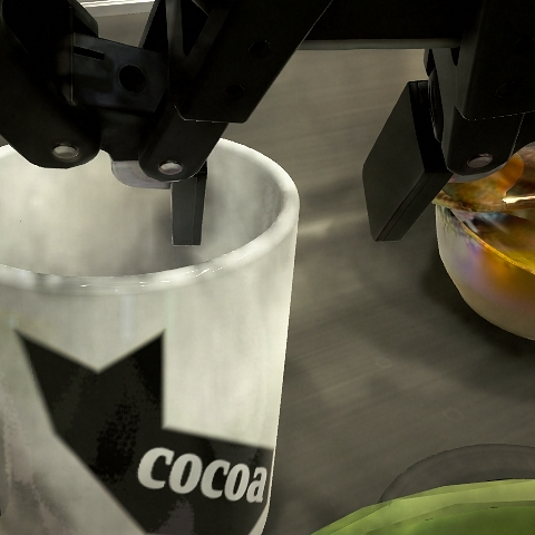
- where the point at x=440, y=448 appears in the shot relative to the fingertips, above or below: Below
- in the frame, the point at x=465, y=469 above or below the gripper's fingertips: Below
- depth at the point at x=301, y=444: 0.235m
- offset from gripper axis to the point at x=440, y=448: Right by 0.067m, then down by 0.048m
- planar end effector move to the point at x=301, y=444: Right by 0.019m, then down by 0.047m
